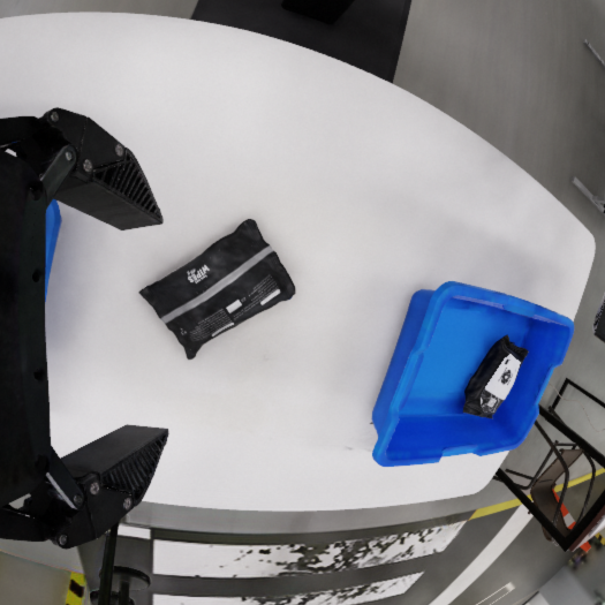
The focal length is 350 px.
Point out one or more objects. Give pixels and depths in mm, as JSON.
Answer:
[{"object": "blue bin", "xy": [439, 356], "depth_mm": 456}, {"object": "black packet", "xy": [221, 275], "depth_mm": 314}, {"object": "desk", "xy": [575, 541], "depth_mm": 680}, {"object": "chair", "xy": [562, 462], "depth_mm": 1311}]

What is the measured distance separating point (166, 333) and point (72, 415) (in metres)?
0.172

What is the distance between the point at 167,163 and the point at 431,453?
18.57 inches

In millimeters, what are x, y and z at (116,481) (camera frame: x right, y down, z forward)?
(-73, 70, 110)

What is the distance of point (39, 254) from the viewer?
6.6 cm

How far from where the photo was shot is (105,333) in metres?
0.328

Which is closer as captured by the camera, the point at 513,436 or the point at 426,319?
the point at 426,319

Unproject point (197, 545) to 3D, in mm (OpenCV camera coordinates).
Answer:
(-542, 1292, 1461)

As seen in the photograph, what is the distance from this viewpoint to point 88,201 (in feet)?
0.396

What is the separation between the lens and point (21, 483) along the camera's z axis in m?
0.051

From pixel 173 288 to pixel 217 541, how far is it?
175.2 centimetres

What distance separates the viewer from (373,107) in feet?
1.095

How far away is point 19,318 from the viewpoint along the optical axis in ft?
0.194

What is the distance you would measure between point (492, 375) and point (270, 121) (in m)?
0.453

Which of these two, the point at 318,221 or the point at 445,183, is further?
the point at 445,183

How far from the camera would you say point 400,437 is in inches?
16.94

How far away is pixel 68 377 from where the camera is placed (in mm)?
328

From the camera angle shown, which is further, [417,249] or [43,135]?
[417,249]
